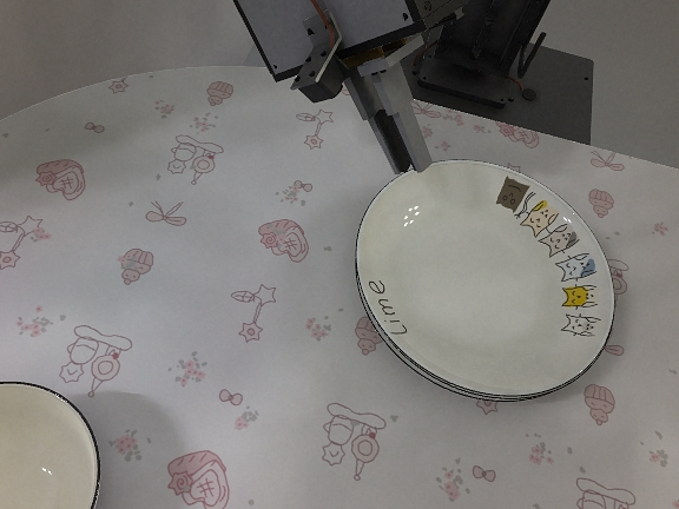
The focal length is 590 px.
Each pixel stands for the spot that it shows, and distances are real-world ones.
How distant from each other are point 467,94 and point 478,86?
30 millimetres

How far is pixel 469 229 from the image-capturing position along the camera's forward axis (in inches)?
19.68

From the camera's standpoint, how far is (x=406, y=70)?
3.672 feet

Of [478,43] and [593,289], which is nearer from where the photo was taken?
[593,289]

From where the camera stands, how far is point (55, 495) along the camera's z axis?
1.224 ft

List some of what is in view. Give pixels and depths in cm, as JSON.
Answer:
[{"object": "white cartoon plate", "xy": [466, 290], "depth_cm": 47.0}]

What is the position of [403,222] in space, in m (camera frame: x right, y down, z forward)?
(0.053, -0.027, 0.486)

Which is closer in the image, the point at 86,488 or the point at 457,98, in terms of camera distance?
the point at 86,488

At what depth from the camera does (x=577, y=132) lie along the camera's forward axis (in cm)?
109.8

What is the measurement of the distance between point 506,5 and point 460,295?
0.73m

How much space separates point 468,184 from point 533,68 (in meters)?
0.78

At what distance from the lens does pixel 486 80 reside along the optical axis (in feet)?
3.65

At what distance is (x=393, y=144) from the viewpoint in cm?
41.8

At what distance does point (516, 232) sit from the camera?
1.648 ft

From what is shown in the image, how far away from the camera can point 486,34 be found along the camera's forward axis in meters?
1.03

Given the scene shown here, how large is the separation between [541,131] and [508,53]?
154 mm

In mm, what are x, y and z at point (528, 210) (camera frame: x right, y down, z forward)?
(161, -38, 504)

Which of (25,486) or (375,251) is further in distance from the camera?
(375,251)
